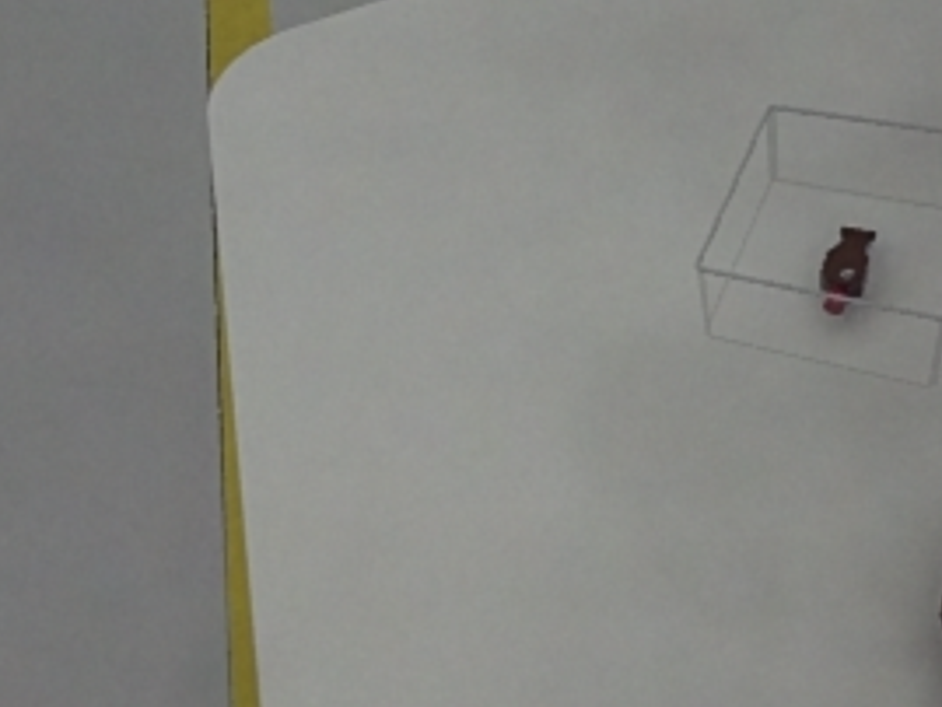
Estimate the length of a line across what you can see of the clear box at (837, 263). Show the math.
Actual size ≈ 9.9 cm
Opposite edges: (815, 360), (872, 119)
Apparent size = sqrt((872 - 815)^2 + (360 - 119)^2) = 248 px
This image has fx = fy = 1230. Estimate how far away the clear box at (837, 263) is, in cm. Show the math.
Depth = focal length * actual size / apparent size = 1230 * 9.9 / 248 = 49.1 cm
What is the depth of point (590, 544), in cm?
44.7
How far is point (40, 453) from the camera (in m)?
1.432
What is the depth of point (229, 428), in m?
1.387
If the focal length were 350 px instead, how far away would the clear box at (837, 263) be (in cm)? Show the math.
Depth = focal length * actual size / apparent size = 350 * 9.9 / 248 = 14.0 cm
